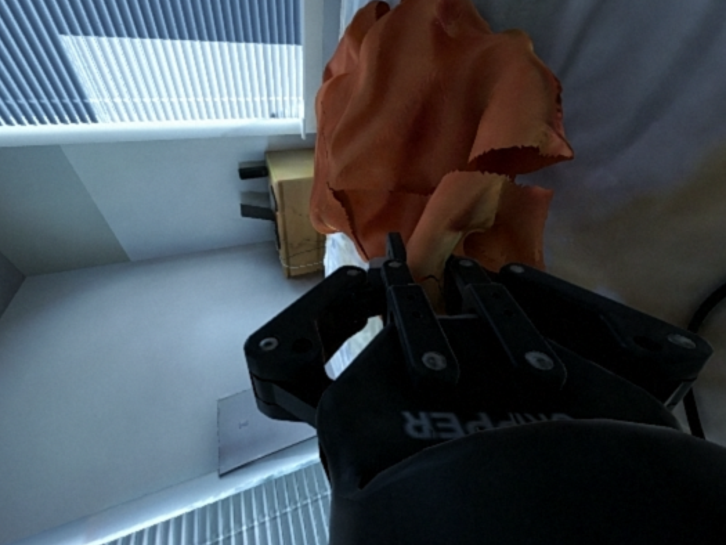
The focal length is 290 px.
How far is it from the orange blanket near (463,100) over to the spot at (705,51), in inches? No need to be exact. 5 in.
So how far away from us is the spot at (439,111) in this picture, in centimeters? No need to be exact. 20 cm.
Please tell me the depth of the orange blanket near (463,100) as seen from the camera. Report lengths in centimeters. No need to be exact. 20 cm.
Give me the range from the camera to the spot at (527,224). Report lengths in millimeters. 157 mm.
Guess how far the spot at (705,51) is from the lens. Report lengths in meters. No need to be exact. 0.16 m.
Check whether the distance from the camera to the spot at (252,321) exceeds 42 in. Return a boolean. True
